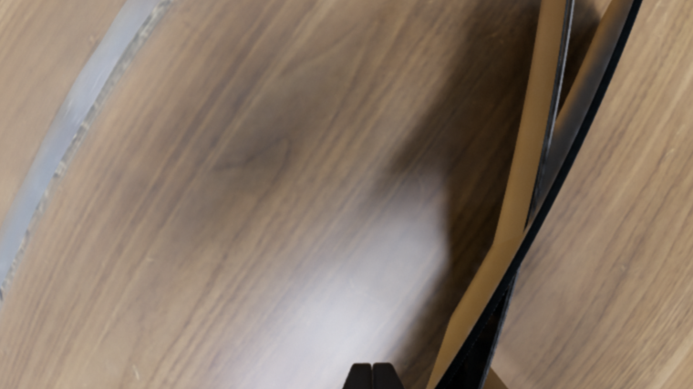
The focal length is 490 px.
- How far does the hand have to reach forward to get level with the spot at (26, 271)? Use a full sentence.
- The gripper's remaining advance to be level with the spot at (26, 271) is 10.6 centimetres.
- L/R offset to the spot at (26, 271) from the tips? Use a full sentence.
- Taken left-right from the claw, the spot at (26, 271) is located 19.0 centimetres to the left.
